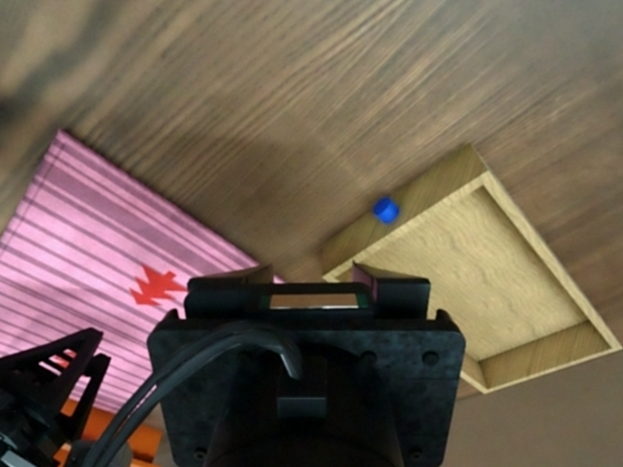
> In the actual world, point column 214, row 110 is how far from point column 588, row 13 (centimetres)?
25.2
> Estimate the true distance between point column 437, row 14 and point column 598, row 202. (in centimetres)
22.0
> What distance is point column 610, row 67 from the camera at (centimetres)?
23.1
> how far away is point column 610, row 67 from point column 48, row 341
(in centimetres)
65.4
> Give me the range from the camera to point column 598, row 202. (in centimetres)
30.0
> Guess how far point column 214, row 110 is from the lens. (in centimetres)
26.5
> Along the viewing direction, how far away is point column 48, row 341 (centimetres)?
47.8
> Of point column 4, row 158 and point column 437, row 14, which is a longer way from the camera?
point column 4, row 158
